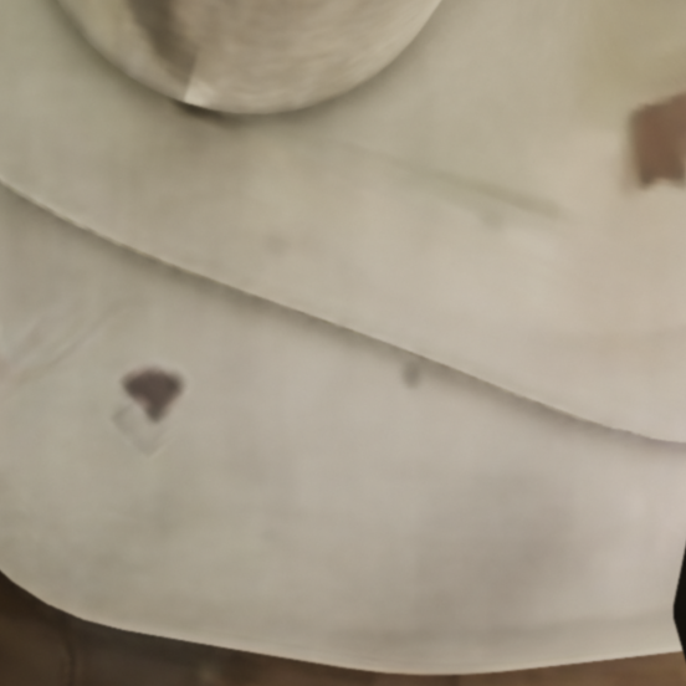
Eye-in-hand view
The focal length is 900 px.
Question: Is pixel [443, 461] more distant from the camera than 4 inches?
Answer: Yes

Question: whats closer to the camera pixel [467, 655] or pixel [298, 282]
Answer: Pixel [298, 282]

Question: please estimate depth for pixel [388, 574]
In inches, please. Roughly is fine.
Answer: Approximately 6 inches

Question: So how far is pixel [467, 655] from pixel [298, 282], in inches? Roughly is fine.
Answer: Approximately 3 inches

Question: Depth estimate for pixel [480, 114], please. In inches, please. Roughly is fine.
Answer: Approximately 5 inches

